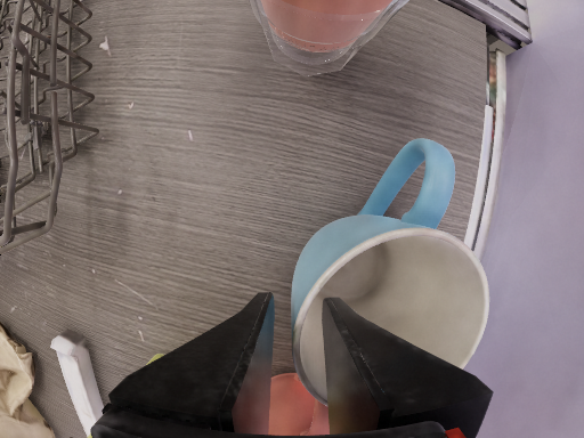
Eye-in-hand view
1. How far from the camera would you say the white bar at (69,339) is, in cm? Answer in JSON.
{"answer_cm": 18.3}
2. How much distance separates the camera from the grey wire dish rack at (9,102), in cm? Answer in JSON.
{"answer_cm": 7.7}
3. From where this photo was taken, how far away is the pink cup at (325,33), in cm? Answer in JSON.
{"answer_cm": 10.3}
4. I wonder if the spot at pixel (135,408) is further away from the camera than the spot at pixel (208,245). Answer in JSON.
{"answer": false}
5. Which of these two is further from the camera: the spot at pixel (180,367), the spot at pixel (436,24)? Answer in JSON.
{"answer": "spot at pixel (436,24)"}
